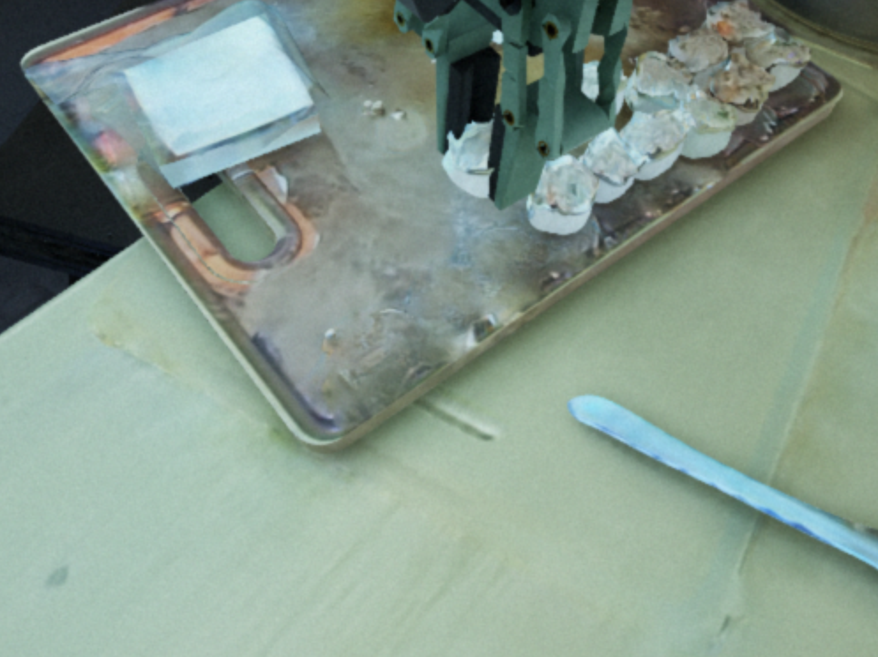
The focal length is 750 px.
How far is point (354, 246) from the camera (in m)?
0.368
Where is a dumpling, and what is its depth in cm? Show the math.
Pixel: (460, 154)
Opposite edges: (468, 125), (468, 192)
Size in pixels = 192 - 125 = 67 px
Physical size: about 3.0 cm
Distance = focal length * physical size / size in pixels = 750 * 3.0 / 67 = 33.6 cm
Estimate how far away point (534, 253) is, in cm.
37.2
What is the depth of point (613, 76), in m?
0.270
